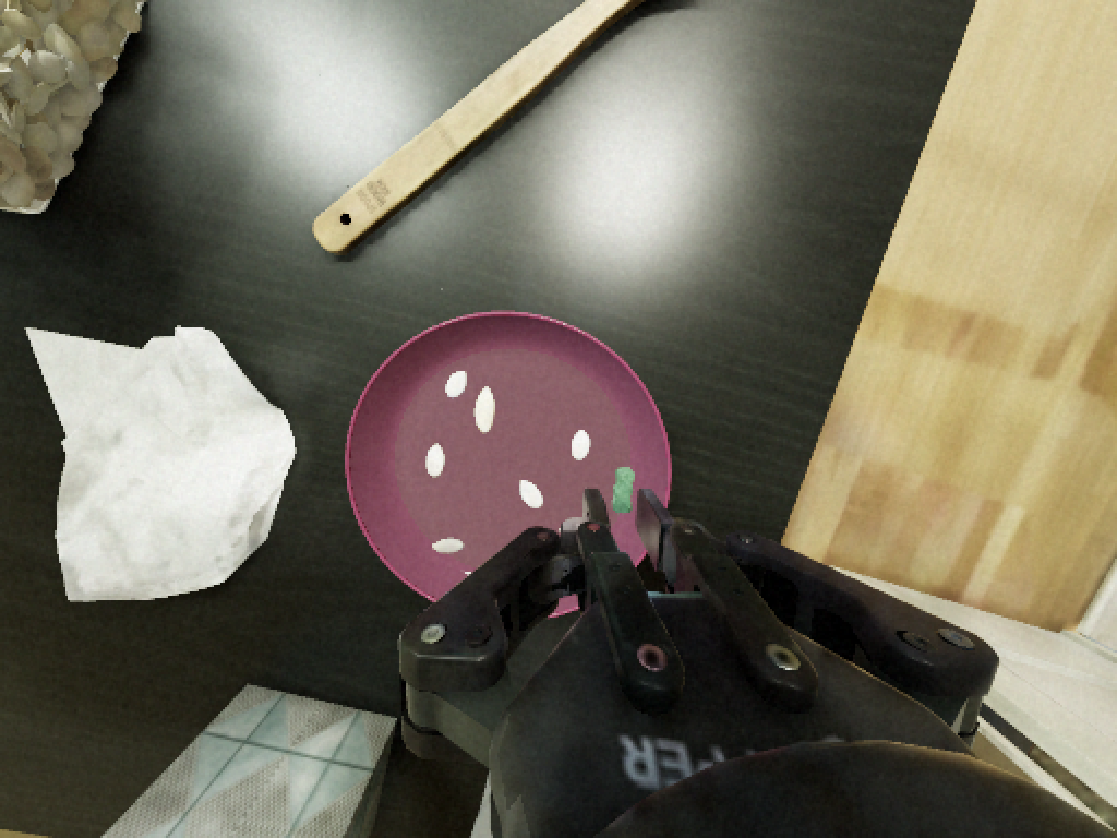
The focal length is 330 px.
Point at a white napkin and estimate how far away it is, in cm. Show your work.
Pixel: (188, 474)
Opposite edges: (153, 338), (189, 591)
Apparent span = sqrt((189 - 153)^2 + (591 - 338)^2) = 256 px
Real span: about 16.0 cm
Depth = focal length * real span / apparent span = 330 * 16.0 / 256 = 20.6 cm
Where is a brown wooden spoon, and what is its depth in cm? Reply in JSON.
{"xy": [463, 121], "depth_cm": 17.2}
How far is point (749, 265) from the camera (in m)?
0.191
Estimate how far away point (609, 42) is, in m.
0.172
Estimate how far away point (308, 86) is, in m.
0.176
